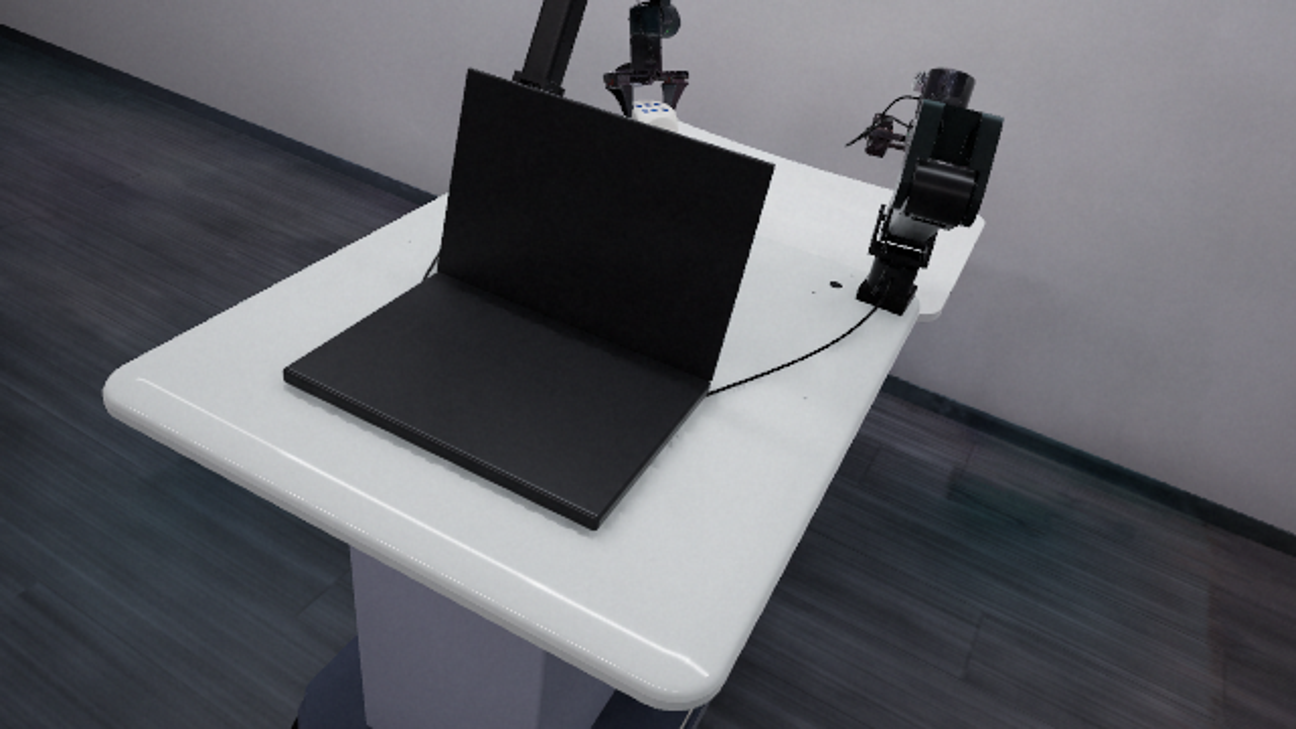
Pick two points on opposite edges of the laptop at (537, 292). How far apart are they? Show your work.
Actual size ~ 41.0 cm
Opposite edges: (455, 463), (623, 115)
Apparent size = sqrt((623 - 455)**2 + (463 - 115)**2) = 386 px
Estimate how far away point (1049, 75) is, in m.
1.84
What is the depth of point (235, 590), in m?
1.63
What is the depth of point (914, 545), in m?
1.93
